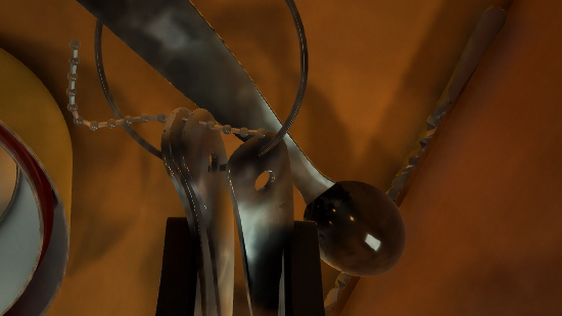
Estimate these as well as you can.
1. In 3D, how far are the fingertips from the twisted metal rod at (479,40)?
About 101 mm from the twisted metal rod at (479,40).
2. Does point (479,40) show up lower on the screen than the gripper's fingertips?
No.
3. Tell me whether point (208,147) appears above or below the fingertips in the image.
In the image, point (208,147) is above the fingertips.
